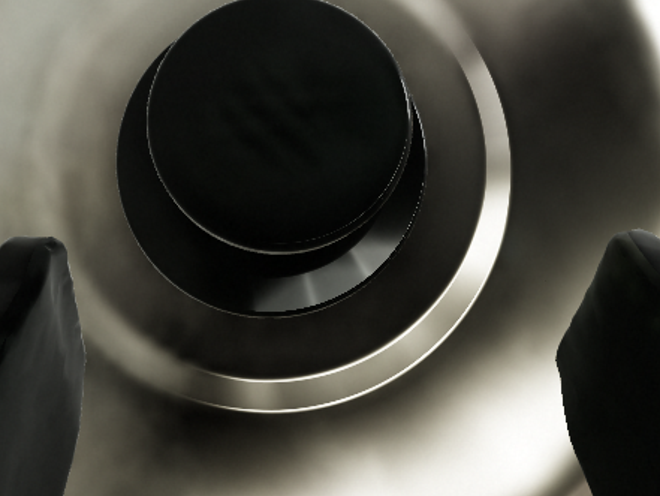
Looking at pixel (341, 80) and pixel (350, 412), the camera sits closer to pixel (341, 80).
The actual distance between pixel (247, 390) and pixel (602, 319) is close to 6.5 cm.
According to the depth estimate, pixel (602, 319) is 8.5 cm from the camera.
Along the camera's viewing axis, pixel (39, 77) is 13.2 cm out.
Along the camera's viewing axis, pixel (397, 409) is 13.6 cm out.
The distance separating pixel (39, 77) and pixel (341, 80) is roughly 6.2 cm.
